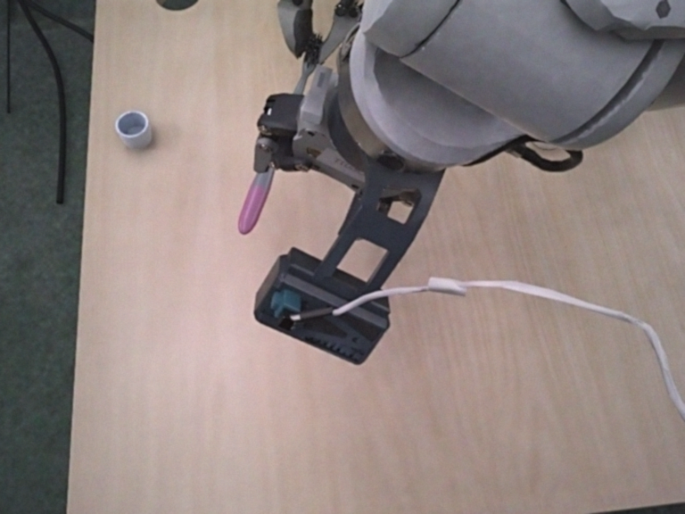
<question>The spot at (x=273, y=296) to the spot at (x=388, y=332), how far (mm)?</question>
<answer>242</answer>
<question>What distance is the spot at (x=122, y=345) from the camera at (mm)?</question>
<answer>564</answer>
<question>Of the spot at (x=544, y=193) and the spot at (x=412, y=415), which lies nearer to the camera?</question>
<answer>spot at (x=412, y=415)</answer>
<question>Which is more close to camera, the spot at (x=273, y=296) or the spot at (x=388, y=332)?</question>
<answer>spot at (x=273, y=296)</answer>
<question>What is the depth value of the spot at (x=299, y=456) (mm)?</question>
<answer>528</answer>
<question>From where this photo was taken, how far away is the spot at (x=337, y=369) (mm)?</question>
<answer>558</answer>
